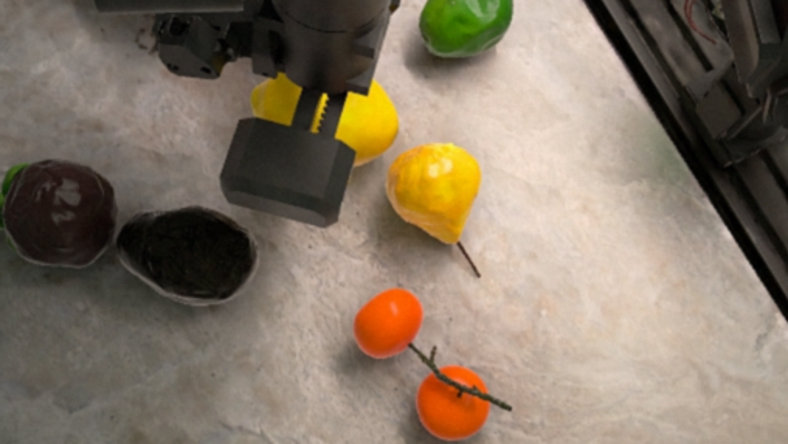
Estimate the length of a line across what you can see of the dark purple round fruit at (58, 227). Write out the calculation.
True size ~ 5.9 cm
Endpoints: (58, 158), (58, 265)
Size in pixels = 265 - 158 = 107 px
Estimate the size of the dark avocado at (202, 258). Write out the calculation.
True size ~ 7.7 cm
Endpoints: (125, 225), (252, 279)
Size in pixels = sqrt((252 - 125)**2 + (279 - 225)**2) = 138 px
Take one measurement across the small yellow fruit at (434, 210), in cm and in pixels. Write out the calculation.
True size ~ 4.6 cm
Endpoints: (395, 210), (471, 210)
Size in pixels = 471 - 395 = 76 px
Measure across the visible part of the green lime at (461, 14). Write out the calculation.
True size ~ 6.1 cm
Endpoints: (420, 14), (513, 14)
Size in pixels = 513 - 420 = 93 px
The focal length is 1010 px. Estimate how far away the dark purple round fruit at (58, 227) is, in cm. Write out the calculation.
Distance = focal length * true size / size in pixels = 1010 * 5.9 / 107 = 55.7 cm
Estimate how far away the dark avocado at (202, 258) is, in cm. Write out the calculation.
Distance = focal length * true size / size in pixels = 1010 * 7.7 / 138 = 56.4 cm
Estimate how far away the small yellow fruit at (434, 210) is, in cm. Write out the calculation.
Distance = focal length * true size / size in pixels = 1010 * 4.6 / 76 = 61.1 cm
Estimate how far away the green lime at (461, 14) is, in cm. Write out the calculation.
Distance = focal length * true size / size in pixels = 1010 * 6.1 / 93 = 66.2 cm
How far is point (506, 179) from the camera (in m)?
0.662
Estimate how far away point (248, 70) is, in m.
0.654
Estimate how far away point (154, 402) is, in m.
0.572
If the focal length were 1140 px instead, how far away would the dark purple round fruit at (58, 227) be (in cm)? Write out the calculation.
Distance = focal length * true size / size in pixels = 1140 * 5.9 / 107 = 62.9 cm
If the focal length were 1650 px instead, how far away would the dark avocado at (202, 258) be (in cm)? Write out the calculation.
Distance = focal length * true size / size in pixels = 1650 * 7.7 / 138 = 92.1 cm
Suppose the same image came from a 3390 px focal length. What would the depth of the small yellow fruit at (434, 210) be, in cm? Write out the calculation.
Distance = focal length * true size / size in pixels = 3390 * 4.6 / 76 = 205.2 cm
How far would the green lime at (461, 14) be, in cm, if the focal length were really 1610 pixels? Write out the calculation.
Distance = focal length * true size / size in pixels = 1610 * 6.1 / 93 = 105.6 cm
